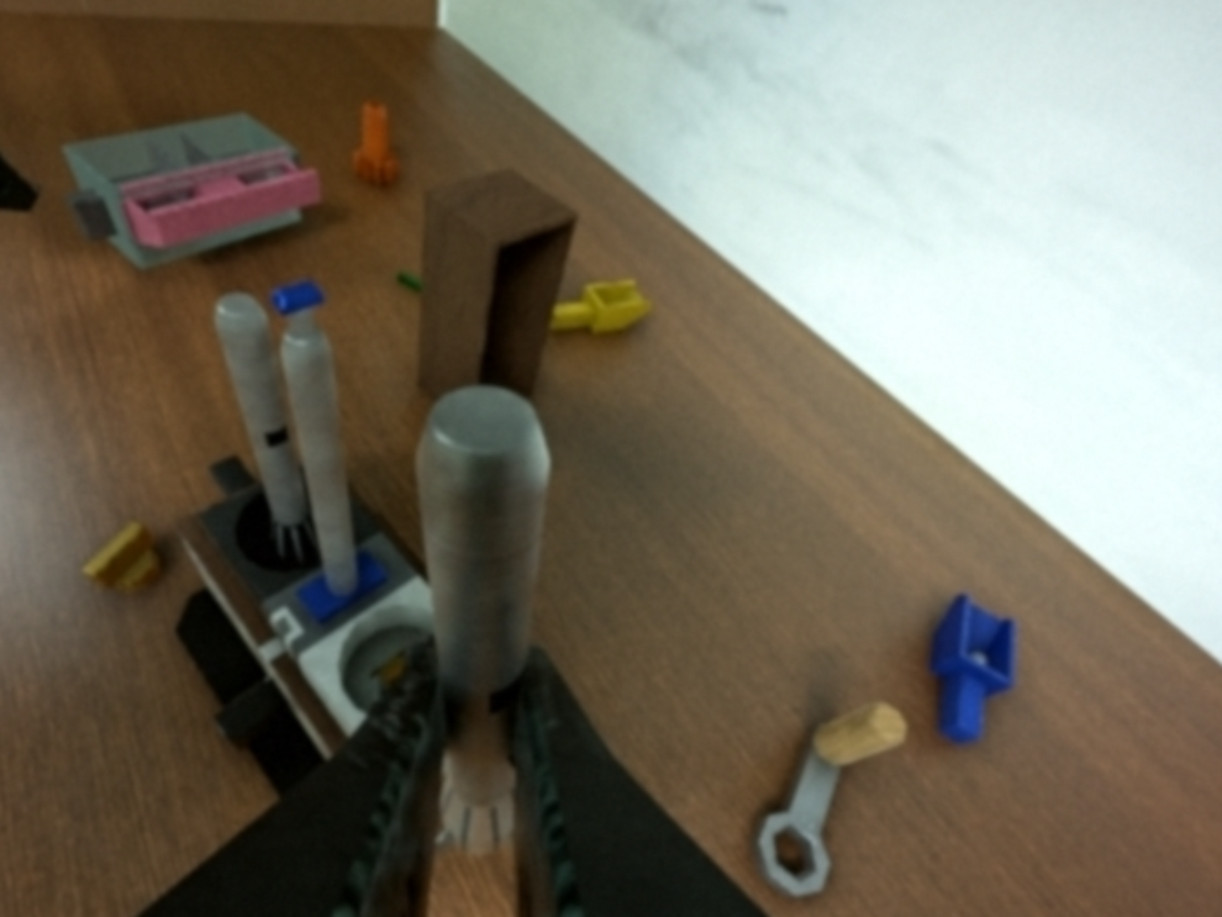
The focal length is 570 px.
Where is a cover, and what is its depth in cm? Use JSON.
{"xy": [484, 296], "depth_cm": 27.8}
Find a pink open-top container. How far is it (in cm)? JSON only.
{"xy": [130, 207], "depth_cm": 35.3}
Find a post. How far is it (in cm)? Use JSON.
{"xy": [322, 448], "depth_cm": 13.8}
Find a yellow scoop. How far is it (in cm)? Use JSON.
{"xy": [618, 300], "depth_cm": 45.5}
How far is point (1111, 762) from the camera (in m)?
0.296
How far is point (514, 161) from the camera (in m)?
0.589
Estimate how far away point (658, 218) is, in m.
0.572
